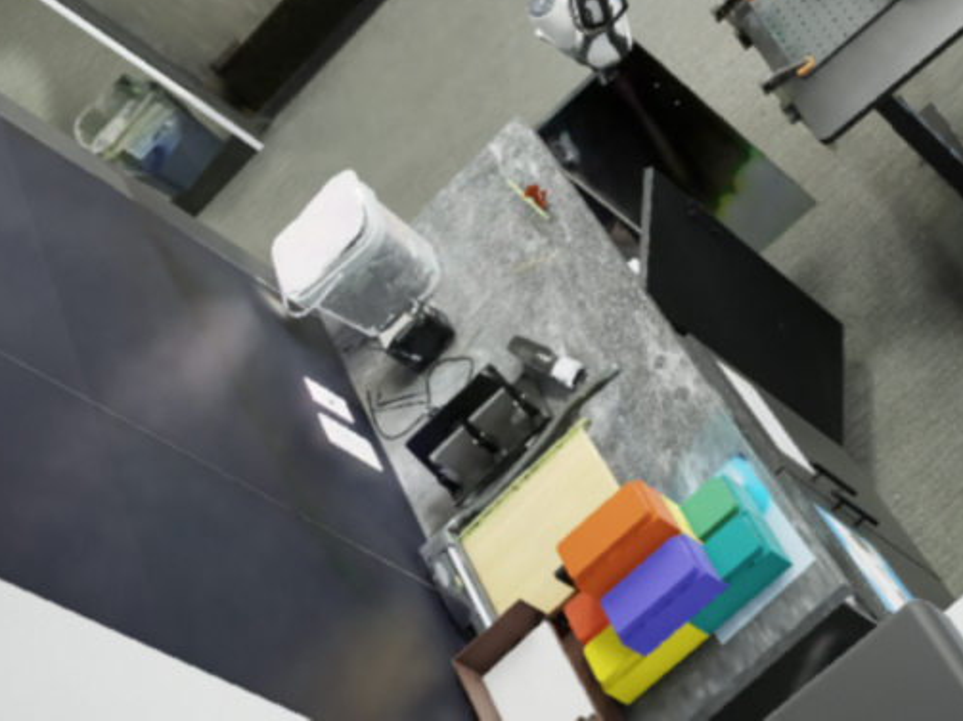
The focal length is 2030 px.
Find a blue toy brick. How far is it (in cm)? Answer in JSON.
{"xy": [671, 584], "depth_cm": 325.2}
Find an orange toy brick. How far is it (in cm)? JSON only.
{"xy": [632, 538], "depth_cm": 328.5}
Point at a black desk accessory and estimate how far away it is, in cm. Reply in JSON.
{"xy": [489, 448], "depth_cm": 382.5}
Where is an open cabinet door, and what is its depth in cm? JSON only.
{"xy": [695, 287], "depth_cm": 400.5}
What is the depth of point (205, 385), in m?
3.632
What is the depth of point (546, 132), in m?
4.298
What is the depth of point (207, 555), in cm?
311.4
